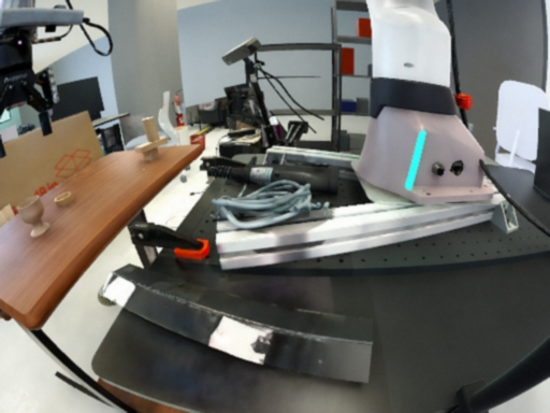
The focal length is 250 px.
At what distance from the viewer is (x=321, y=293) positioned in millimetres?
243

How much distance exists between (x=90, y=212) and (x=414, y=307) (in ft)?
1.573

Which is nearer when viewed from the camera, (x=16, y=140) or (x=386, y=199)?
(x=386, y=199)

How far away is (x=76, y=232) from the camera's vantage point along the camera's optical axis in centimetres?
29.6

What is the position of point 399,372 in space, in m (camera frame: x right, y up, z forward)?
(0.100, -0.133, 0.155)

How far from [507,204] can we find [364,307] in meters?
0.316

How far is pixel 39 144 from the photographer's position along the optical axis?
0.437 meters

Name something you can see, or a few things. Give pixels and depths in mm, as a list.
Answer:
- wooden cup (27, 208): 256 mm
- long dark angled strip (281, 340): 181 mm
- long wooden plank block (163, 140): 581 mm
- corded black cylinder (304, 180): 405 mm

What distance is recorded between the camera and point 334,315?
0.667 ft

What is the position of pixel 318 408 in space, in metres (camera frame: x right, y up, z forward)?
(0.031, -0.145, 0.140)

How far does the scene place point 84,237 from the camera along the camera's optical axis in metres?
0.287

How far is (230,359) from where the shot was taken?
0.180 metres

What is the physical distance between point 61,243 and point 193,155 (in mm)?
396

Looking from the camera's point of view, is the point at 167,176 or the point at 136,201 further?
the point at 167,176

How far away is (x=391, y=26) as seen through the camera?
0.223 m

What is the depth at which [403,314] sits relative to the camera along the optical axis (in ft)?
0.678

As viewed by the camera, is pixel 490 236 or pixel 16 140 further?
pixel 16 140

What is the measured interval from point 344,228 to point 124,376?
25.7cm
